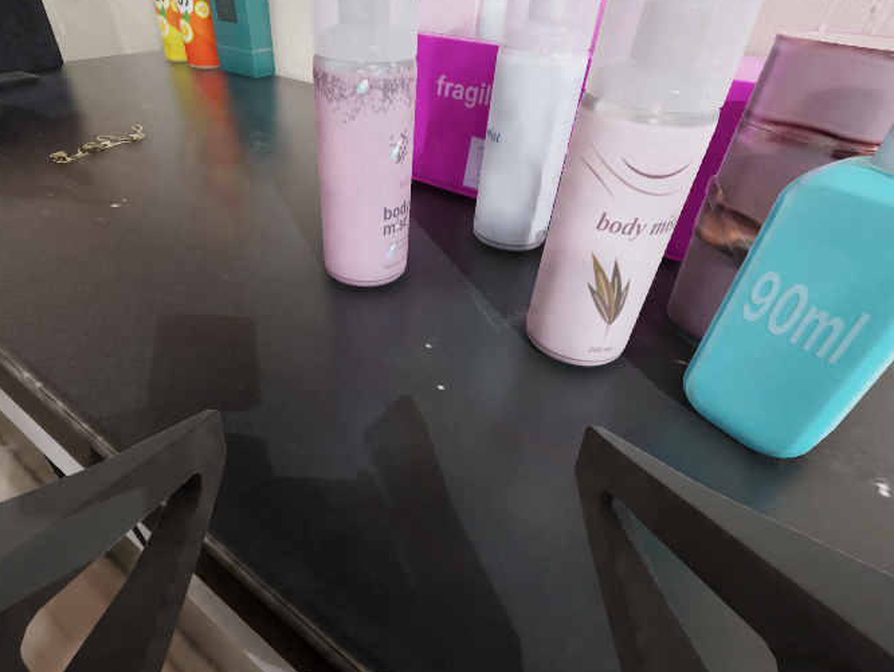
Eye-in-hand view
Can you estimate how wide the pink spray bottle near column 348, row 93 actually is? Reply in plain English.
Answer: Roughly 0.051 m.
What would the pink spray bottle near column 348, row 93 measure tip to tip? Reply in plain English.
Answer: close to 0.116 m
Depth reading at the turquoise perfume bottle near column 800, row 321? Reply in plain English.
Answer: 0.182 m, roughly.
